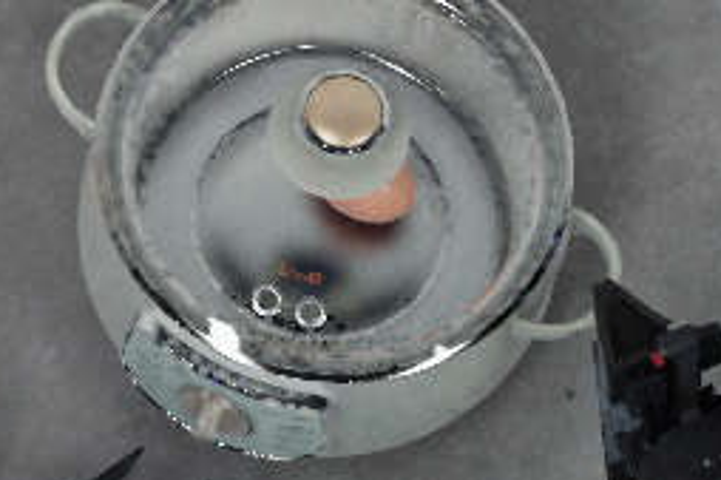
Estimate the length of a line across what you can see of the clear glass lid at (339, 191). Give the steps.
True size ≈ 23.3 cm
Endpoints: (97, 191), (569, 191)
Size in the image = 569 - 97 = 472 px
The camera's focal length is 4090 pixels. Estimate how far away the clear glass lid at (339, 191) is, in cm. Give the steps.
Distance from the camera = focal length * true size / size in the image = 4090 * 23.3 / 472 = 201.9 cm
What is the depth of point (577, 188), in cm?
216.9
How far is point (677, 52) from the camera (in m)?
2.194
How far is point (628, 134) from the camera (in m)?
2.179
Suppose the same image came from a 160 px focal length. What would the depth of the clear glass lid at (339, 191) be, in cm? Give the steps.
Distance from the camera = focal length * true size / size in the image = 160 * 23.3 / 472 = 7.9 cm
